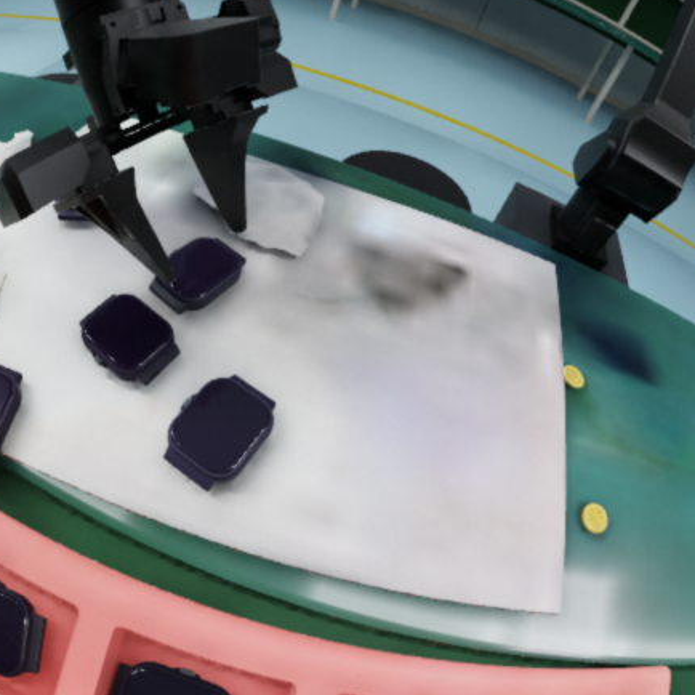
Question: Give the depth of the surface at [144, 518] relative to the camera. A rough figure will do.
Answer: Looking through the camera, the surface at [144, 518] is about 8 inches away.

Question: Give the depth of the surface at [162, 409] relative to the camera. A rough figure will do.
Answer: Looking through the camera, the surface at [162, 409] is about 10 inches away.

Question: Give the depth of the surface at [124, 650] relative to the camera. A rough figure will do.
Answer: Looking through the camera, the surface at [124, 650] is about 7 inches away.

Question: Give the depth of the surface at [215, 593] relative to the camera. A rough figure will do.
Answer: Looking through the camera, the surface at [215, 593] is about 8 inches away.

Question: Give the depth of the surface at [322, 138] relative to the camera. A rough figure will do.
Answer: Looking through the camera, the surface at [322, 138] is about 70 inches away.

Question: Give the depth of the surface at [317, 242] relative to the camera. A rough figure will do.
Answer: Looking through the camera, the surface at [317, 242] is about 13 inches away.

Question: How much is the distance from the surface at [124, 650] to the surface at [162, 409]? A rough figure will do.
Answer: The surface at [124, 650] and the surface at [162, 409] are 5 inches apart.

